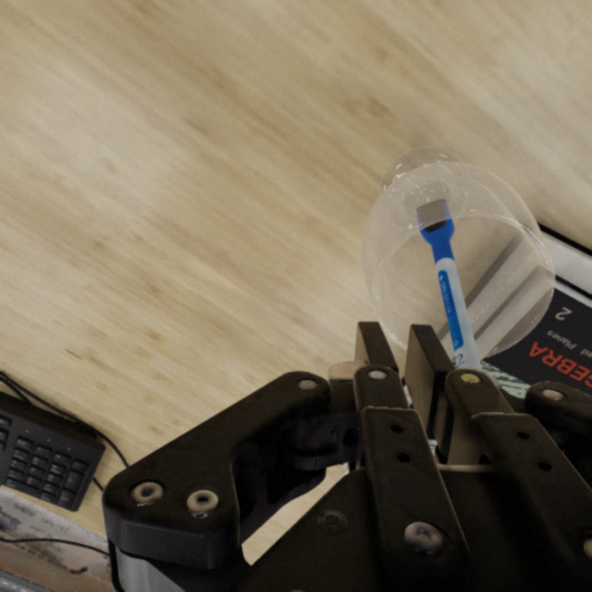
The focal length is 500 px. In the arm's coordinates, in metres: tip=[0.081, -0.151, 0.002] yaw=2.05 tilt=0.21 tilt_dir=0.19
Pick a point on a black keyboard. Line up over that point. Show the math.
Black keyboard: at (48, 439)
Going straight down, the gripper lands at: (381, 258)
Offset right in the image ≈ -0.279 m
Offset up in the image ≈ -0.270 m
Image right, in the arm's axes = (cos(yaw), sin(yaw)) = (cos(2.05), sin(2.05)) = (-0.461, 0.887)
Image up, in the arm's axes = (-sin(yaw), cos(yaw)) = (-0.887, -0.461)
Move = offset right · image right + offset up · image up = -0.279 · (-0.461, 0.887) + (-0.270) · (-0.887, -0.461) = (0.368, -0.123) m
Goal = tip + move = (0.081, -0.151) + (0.368, -0.123) = (0.449, -0.274) m
Length of the move = √(0.368² + (-0.123)²) = 0.388 m
Lined up before moving (within 0.02 m)? 0.388 ≥ 0.02, so no
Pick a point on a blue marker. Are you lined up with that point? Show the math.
Blue marker: at (462, 351)
Going straight down, the gripper lands at: (381, 258)
Offset right in the image ≈ 0.041 m
Offset up in the image ≈ -0.034 m
Image right, in the arm's axes = (cos(yaw), sin(yaw)) = (cos(2.05), sin(2.05)) = (-0.461, 0.887)
Image up, in the arm's axes = (-sin(yaw), cos(yaw)) = (-0.887, -0.461)
Move = offset right · image right + offset up · image up = 0.041 · (-0.461, 0.887) + (-0.034) · (-0.887, -0.461) = (0.011, 0.052) m
Goal = tip + move = (0.081, -0.151) + (0.011, 0.052) = (0.092, -0.099) m
Length of the move = √(0.011² + 0.052²) = 0.053 m
Lined up (within 0.02 m)? 0.053 ≥ 0.02, so no
